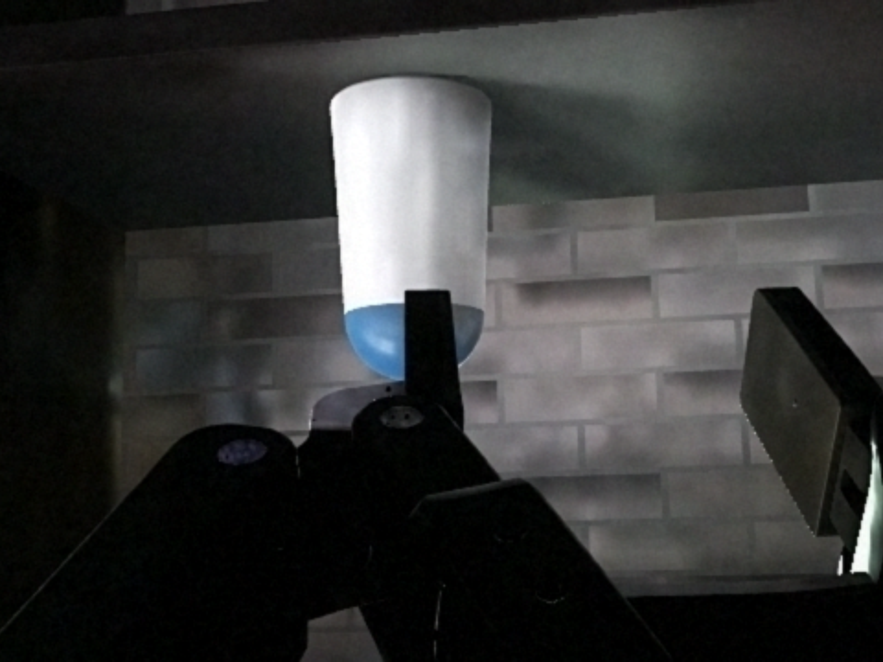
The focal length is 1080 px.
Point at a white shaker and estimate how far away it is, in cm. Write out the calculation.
Location: (431, 190)
Edge pixels: (338, 228), (487, 228)
Size in the image = 487 - 338 = 149 px
Physical size ≈ 3.1 cm
Distance from the camera = focal length × physical size / size in the image = 1080 × 3.1 / 149 = 22.5 cm
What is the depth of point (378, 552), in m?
0.12
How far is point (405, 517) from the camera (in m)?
0.11
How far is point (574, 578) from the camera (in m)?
0.09
